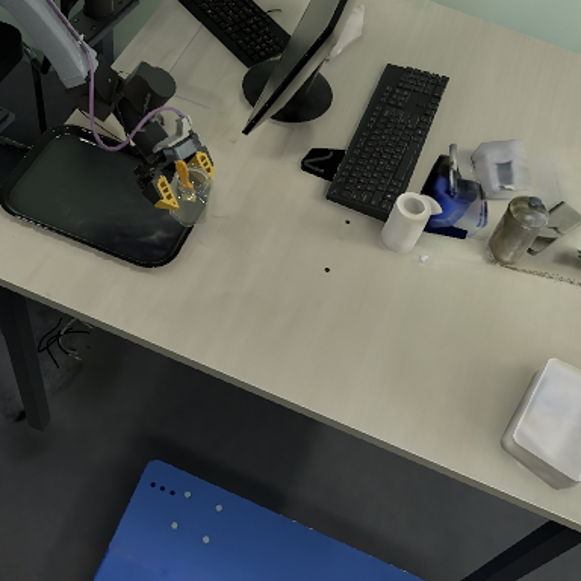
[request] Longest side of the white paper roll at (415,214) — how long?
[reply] It's about 0.12 m long.
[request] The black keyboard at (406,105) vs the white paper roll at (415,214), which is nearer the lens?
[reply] Pretty sure it's the white paper roll.
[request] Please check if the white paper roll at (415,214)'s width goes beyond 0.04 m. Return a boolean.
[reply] True
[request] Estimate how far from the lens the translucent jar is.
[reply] It's 1.30 m away.
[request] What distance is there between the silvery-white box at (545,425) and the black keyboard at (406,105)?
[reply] Just about 0.77 m.
